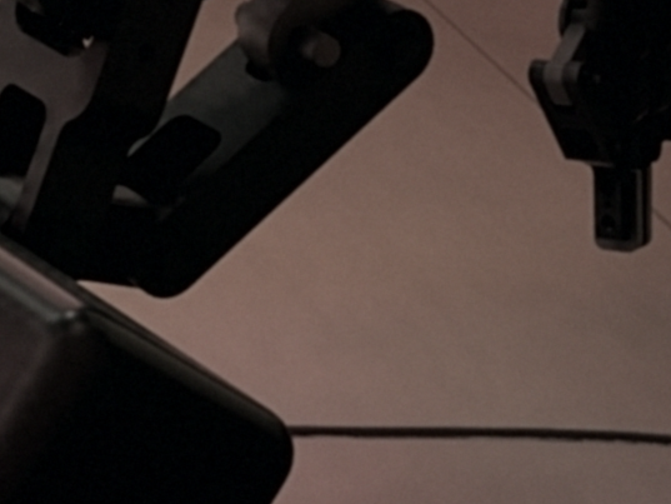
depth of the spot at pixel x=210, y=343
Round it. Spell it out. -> One hundred ninety-two centimetres
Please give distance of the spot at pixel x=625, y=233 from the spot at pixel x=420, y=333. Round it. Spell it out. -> Sixty-five centimetres
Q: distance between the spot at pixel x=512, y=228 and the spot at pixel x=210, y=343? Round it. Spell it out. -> Thirty-four centimetres
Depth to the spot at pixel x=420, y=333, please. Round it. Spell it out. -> One hundred ninety-four centimetres
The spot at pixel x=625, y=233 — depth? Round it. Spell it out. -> One hundred thirty centimetres
